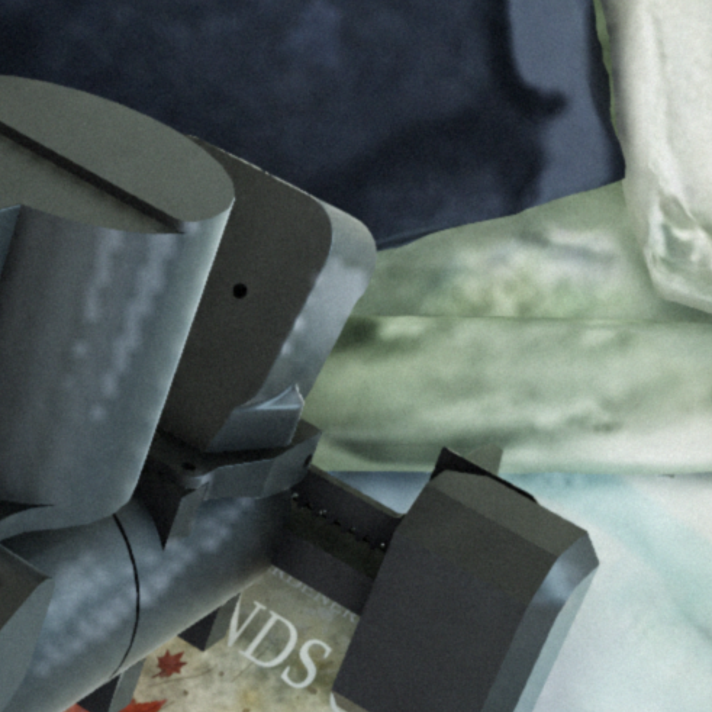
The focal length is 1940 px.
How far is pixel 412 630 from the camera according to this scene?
423mm

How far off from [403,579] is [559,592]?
34 millimetres

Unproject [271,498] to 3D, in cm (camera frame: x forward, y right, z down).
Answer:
(43.2, -1.9, 3.2)

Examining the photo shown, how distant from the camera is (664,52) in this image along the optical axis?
55.8 centimetres

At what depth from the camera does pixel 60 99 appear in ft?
1.14

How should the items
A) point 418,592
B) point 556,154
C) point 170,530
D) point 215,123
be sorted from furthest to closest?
point 556,154
point 215,123
point 418,592
point 170,530

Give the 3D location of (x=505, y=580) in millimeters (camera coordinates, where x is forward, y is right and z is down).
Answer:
(412, 32, 48)

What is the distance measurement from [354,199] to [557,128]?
69 millimetres

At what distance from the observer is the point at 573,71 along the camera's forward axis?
21.52 inches

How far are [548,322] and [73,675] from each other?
0.23 meters

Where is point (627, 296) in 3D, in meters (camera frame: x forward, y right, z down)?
(0.567, 0.079, -0.017)

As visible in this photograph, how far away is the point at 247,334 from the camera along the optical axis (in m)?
0.40

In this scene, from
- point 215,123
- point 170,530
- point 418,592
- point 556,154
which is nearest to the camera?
point 170,530

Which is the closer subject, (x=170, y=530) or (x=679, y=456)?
(x=170, y=530)

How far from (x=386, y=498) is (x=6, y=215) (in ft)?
0.86

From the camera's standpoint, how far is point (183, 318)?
13.12 inches

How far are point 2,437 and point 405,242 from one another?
24.5cm

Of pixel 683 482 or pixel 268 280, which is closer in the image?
pixel 268 280

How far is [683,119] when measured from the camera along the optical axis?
558mm

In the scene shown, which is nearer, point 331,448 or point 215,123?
point 215,123

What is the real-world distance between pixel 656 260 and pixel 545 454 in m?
0.06

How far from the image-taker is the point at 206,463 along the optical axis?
0.40 meters

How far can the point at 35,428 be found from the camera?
32.4cm
